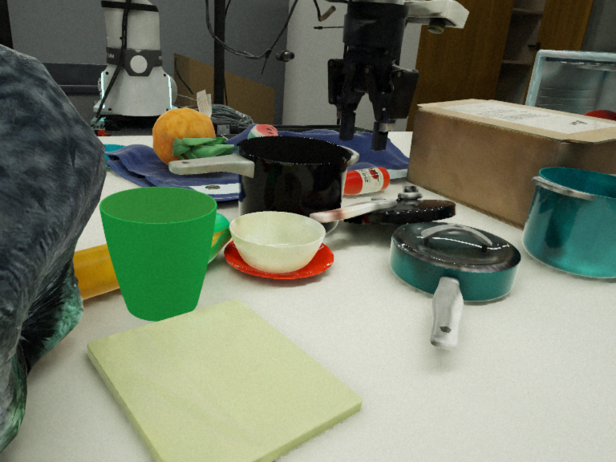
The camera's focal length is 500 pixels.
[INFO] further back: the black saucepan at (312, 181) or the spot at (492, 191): The spot at (492, 191).
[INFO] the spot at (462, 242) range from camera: 46.4 cm.
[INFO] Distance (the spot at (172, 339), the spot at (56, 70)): 155.8 cm.
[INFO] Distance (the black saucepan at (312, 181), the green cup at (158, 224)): 20.0 cm.
